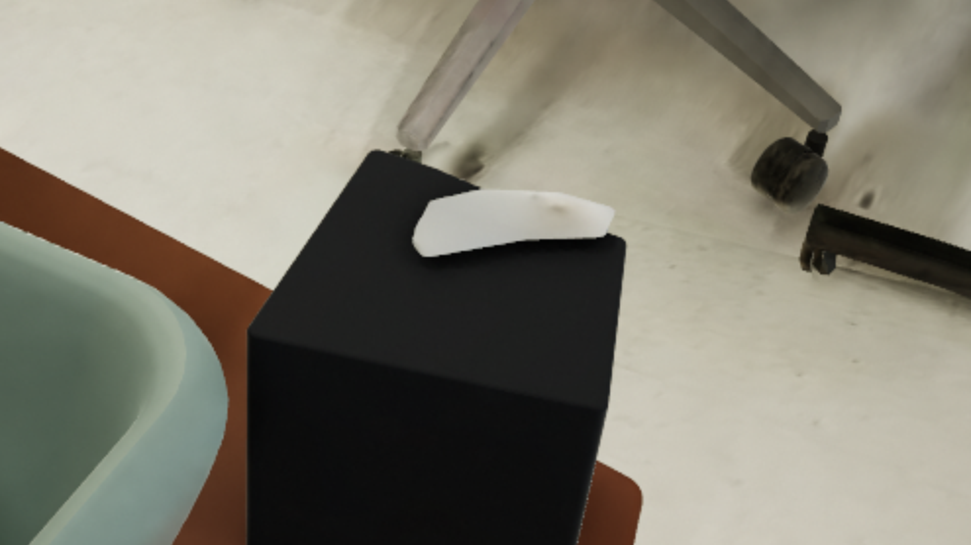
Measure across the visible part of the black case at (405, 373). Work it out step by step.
Physical size ~ 12.9 cm
Edges: (247, 338), (606, 419)
Size in pixels = sqrt((606 - 247)**2 + (419 - 338)**2) = 368 px
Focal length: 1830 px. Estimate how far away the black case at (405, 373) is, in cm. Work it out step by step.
Distance from the camera = focal length * physical size / size in pixels = 1830 * 12.9 / 368 = 64.1 cm
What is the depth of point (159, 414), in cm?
58.8
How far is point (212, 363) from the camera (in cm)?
61.7
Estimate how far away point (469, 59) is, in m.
1.71
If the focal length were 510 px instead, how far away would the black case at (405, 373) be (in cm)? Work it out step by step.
Distance from the camera = focal length * physical size / size in pixels = 510 * 12.9 / 368 = 17.9 cm
